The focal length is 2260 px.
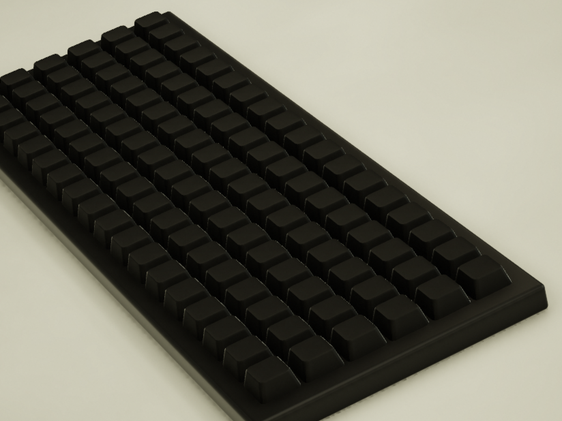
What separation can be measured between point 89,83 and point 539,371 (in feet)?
1.106

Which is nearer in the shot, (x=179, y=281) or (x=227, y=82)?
(x=179, y=281)

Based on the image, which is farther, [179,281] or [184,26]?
[184,26]

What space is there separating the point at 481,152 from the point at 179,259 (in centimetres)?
14.7

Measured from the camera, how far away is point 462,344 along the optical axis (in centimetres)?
86.7

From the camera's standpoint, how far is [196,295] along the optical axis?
2.985 ft

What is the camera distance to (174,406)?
0.881m

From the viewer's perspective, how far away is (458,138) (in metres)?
1.011

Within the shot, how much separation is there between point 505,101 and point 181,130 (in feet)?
0.489

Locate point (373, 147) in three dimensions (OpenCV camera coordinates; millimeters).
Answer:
(42, -29, 1021)

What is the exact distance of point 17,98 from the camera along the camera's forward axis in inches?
43.46

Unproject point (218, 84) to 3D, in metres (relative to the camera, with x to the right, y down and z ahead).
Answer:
(-0.029, -0.060, 1.065)

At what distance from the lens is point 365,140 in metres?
1.028

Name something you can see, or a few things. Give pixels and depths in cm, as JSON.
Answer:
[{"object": "keyboard", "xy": [293, 220], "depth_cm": 94.3}]

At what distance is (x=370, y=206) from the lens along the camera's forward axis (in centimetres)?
94.3

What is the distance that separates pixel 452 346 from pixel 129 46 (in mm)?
322

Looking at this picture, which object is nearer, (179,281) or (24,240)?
(179,281)

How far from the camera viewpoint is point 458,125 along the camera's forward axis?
1021mm
